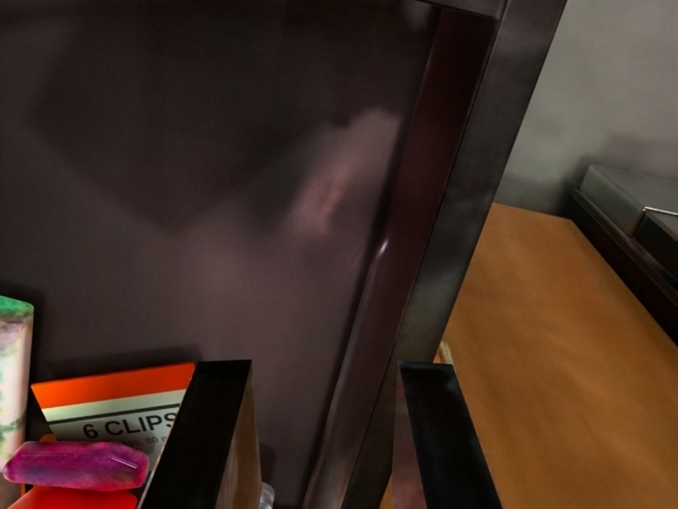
Could you estimate how far the purple clip @ (49, 468) is from the camera?
[1] 13 cm
[2] 25 cm
[3] 46 cm
2
What's the depth to the point at (402, 42)?
[1] 20 cm
[2] 11 cm
1
Which sits closer to the camera, the point at (43, 421) or the point at (150, 250), in this frame?
[1] the point at (150, 250)
[2] the point at (43, 421)
1
